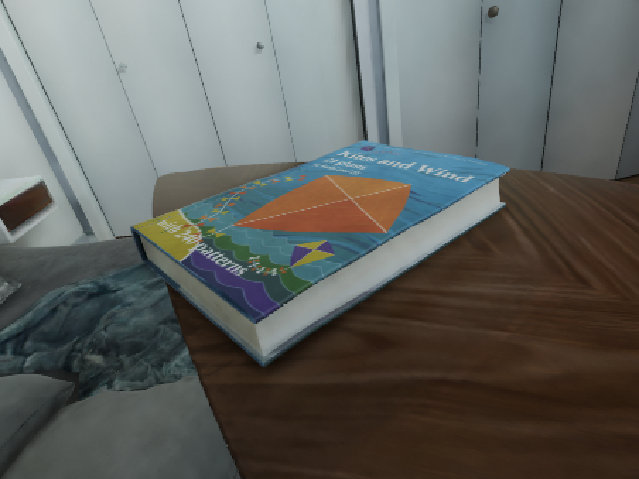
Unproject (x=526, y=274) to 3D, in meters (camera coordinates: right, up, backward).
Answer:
(0.124, -0.021, -0.247)

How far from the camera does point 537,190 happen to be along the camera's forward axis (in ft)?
1.149

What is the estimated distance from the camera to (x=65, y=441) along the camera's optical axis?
0.577 metres

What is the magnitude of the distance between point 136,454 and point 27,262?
116.5cm

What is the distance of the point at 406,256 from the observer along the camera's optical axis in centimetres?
26.6

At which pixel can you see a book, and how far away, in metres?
[380,199], 0.287 metres

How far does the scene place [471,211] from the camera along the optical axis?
12.03 inches

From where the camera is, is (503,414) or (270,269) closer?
(503,414)

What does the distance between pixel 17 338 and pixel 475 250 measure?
45.08 inches

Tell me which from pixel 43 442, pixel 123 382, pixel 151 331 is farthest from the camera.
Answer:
pixel 151 331

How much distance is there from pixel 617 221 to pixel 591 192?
0.052 metres

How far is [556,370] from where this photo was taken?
0.183m

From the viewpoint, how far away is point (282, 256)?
0.232 meters

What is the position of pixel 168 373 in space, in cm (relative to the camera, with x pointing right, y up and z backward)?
(-28.7, -25.8, -83.0)

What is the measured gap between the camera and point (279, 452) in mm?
166

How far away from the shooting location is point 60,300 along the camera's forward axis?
1079 mm

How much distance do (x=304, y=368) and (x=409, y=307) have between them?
6.9 cm

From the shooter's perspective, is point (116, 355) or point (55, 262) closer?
point (116, 355)
